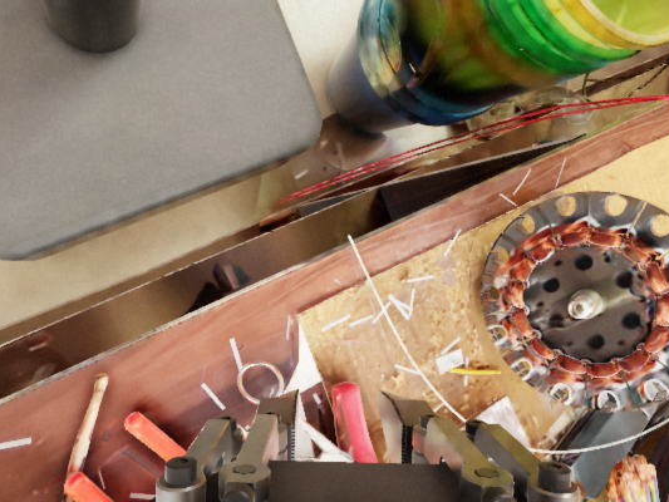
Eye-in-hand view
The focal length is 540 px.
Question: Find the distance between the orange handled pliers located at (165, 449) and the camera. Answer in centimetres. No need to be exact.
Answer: 29 cm

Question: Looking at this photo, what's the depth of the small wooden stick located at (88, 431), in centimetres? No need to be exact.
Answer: 28 cm

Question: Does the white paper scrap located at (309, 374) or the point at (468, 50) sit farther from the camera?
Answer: The point at (468, 50)

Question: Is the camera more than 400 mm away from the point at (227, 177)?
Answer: Yep

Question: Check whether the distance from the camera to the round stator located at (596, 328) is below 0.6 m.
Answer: Yep

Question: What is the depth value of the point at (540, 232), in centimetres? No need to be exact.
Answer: 34 cm

